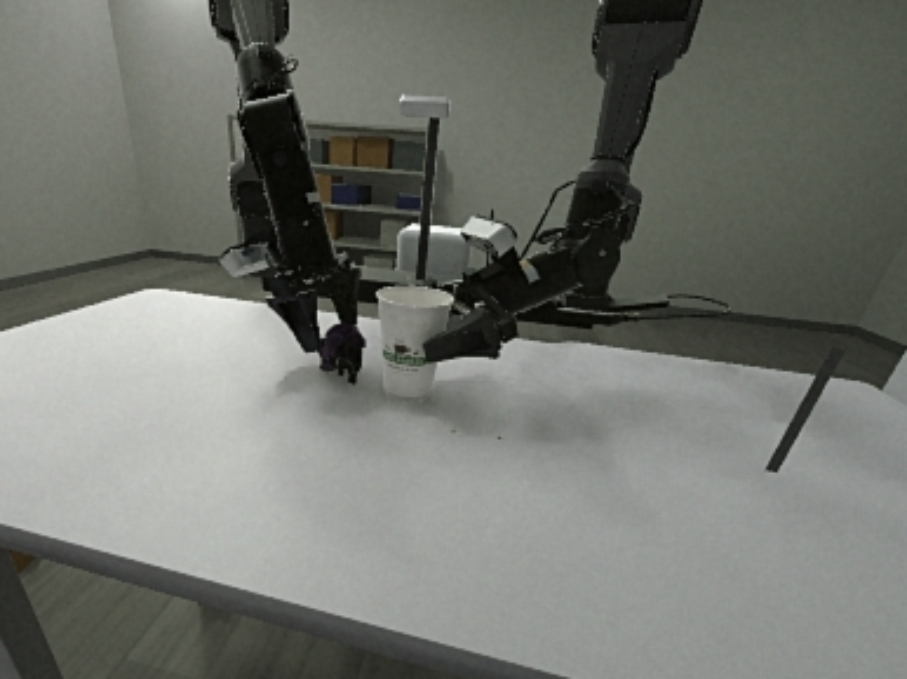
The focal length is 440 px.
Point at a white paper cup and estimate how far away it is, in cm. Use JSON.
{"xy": [405, 308], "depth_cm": 44.8}
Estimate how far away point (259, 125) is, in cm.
44.2
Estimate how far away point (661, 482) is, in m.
0.40
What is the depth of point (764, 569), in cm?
31.5
